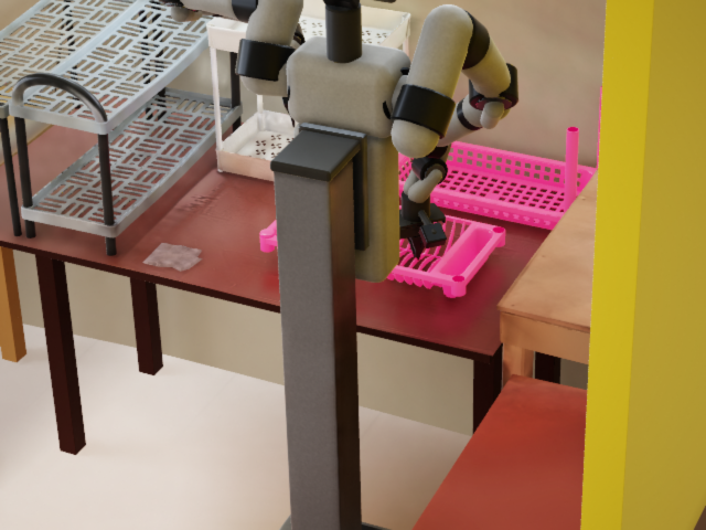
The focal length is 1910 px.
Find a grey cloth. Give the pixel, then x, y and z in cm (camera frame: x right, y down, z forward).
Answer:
(161, 253), at (-38.2, -2.3, 382.0)

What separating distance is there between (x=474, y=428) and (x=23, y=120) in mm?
1102

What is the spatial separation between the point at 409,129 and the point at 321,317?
0.37m

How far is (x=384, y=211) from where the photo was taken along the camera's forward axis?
3275mm

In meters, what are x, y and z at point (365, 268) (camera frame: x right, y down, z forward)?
(0.022, 0.007, 3.334)

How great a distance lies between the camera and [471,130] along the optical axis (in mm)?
3528

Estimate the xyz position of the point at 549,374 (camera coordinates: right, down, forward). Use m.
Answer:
(0.436, 0.243, 4.228)

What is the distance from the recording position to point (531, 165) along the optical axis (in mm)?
4023

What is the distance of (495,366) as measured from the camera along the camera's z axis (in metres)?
3.83

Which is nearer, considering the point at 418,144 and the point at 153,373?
the point at 418,144

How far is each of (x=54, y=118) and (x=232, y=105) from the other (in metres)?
0.61

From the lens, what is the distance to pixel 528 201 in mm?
3969

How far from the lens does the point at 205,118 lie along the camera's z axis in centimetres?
419.7

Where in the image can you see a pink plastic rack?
[568,179]

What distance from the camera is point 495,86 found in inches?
130.77

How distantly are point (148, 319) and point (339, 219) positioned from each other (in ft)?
5.25

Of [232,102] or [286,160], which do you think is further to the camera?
[232,102]

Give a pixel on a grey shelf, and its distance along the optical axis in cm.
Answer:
(68, 34), 406.4 cm

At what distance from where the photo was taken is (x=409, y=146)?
3127mm

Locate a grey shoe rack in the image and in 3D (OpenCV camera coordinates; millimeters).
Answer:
(34, 81), at (-613, -354, 3681)

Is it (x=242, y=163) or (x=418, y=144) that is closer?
(x=418, y=144)
